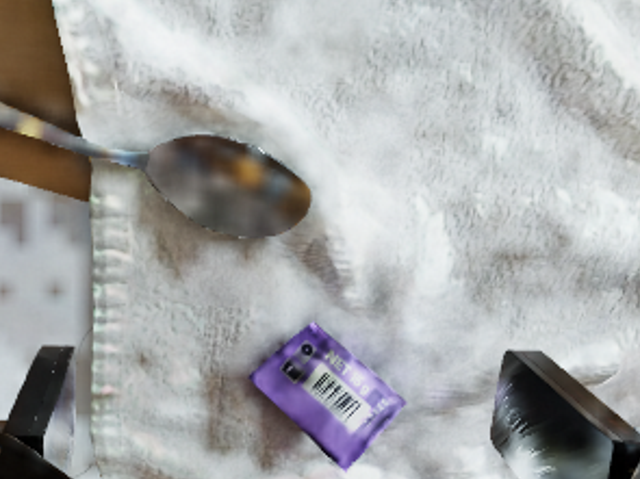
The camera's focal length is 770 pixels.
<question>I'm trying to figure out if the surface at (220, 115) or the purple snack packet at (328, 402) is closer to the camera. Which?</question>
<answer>The surface at (220, 115)</answer>
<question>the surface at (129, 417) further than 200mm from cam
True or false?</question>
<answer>True</answer>
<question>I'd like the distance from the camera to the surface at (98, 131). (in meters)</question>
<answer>About 0.294m</answer>
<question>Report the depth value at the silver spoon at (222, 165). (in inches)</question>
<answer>About 12.5in</answer>
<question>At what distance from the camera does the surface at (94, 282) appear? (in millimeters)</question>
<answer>About 322mm</answer>
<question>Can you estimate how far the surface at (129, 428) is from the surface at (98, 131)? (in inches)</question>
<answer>About 5.8in</answer>
